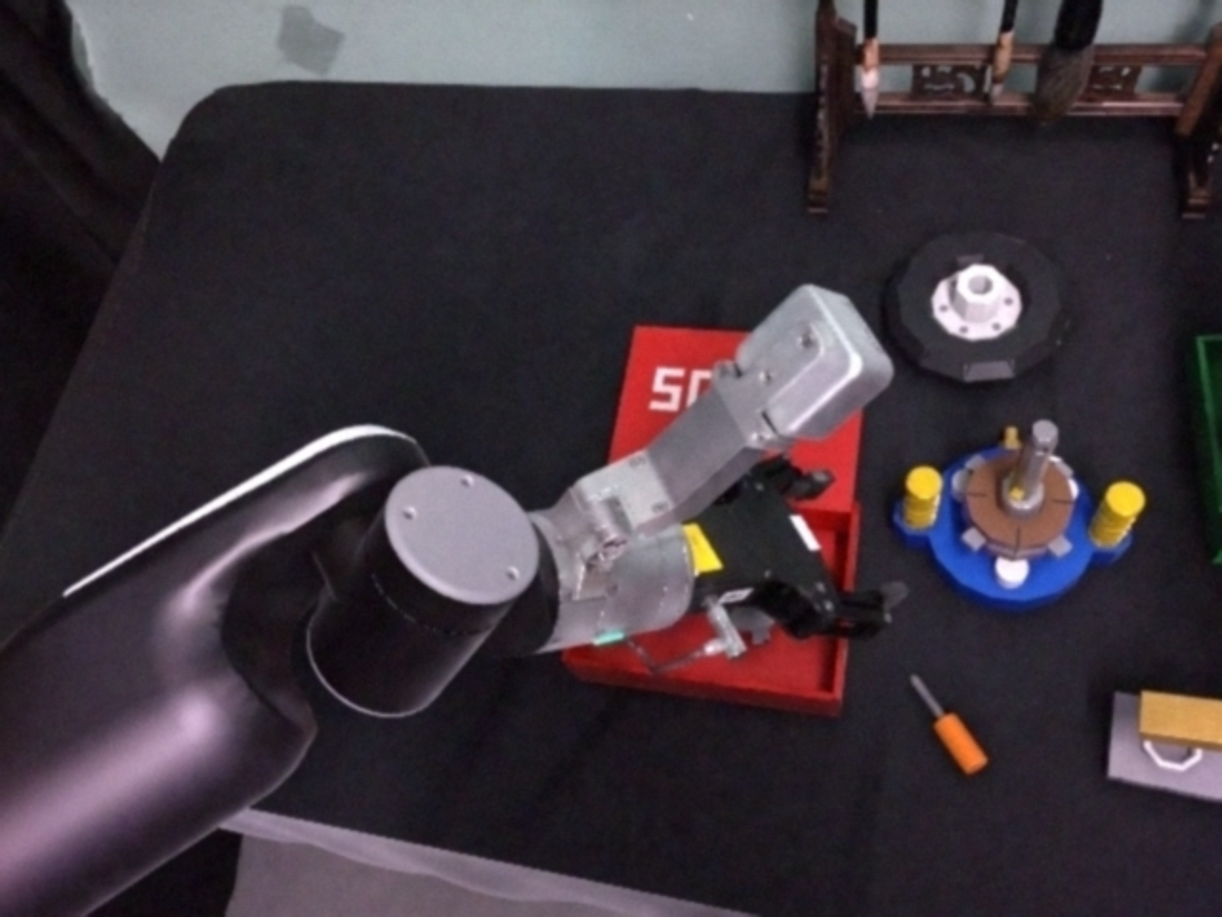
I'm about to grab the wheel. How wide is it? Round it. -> 5 inches
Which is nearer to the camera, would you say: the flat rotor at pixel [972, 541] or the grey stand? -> The grey stand
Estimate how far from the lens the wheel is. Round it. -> 29 inches
